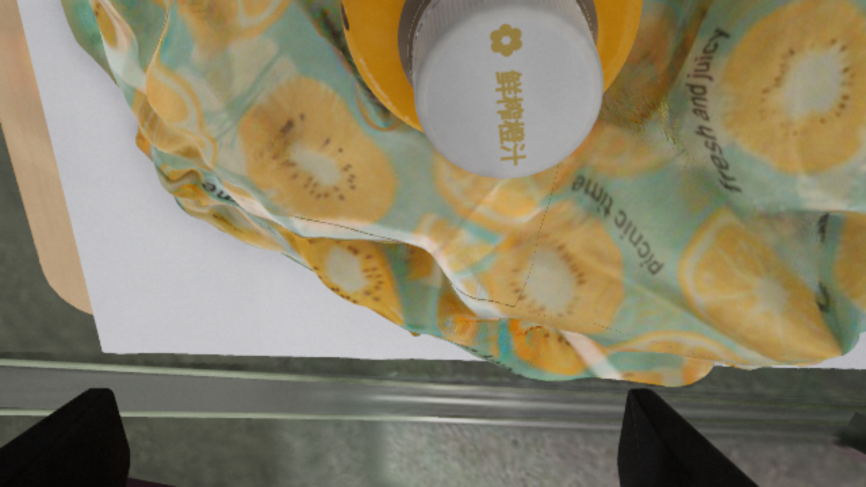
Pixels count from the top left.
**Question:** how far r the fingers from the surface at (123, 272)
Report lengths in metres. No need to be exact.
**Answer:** 0.26 m

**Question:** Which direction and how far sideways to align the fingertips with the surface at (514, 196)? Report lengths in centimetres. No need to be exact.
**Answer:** 3 cm to the right

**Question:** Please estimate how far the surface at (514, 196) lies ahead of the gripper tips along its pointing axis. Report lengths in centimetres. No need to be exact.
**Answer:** 13 cm

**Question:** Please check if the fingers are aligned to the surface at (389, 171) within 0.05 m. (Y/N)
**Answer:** Y

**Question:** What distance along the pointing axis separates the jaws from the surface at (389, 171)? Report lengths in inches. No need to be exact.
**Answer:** 5 in

